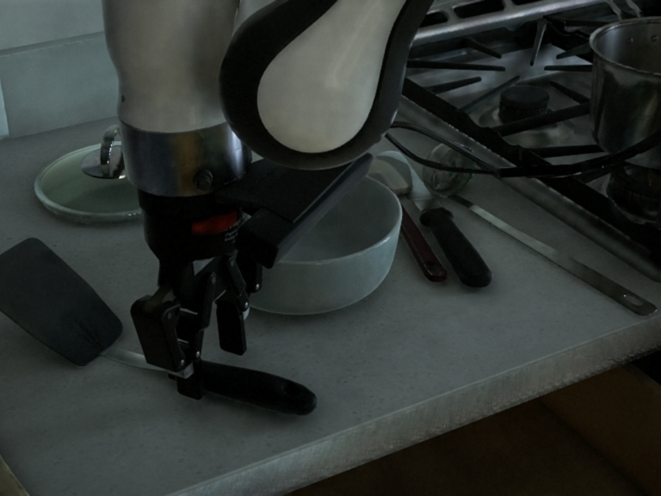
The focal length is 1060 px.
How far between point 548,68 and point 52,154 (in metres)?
0.592

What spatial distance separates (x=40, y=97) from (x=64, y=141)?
5.9 cm

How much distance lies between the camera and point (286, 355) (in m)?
0.855

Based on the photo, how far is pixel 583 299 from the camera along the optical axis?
922 millimetres

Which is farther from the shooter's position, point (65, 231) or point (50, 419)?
point (65, 231)

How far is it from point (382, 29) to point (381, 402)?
0.337 metres

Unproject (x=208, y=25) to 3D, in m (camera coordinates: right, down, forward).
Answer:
(-0.073, -0.134, 0.638)

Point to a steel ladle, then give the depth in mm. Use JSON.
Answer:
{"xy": [595, 279], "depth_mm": 946}

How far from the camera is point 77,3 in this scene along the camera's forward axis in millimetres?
1202

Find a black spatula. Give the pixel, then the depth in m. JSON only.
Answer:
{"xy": [20, 293], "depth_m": 0.850}

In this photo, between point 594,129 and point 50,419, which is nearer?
point 50,419

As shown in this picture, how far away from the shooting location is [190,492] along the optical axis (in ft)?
2.387

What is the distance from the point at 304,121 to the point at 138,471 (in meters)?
0.306

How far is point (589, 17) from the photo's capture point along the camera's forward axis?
4.765 feet

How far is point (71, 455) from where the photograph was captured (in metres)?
0.753

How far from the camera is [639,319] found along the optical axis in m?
0.895

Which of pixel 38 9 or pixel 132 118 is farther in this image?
pixel 38 9

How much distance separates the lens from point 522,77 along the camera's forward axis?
1.420 metres

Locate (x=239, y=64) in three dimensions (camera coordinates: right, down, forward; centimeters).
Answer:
(-4.9, -9.8, 56.8)
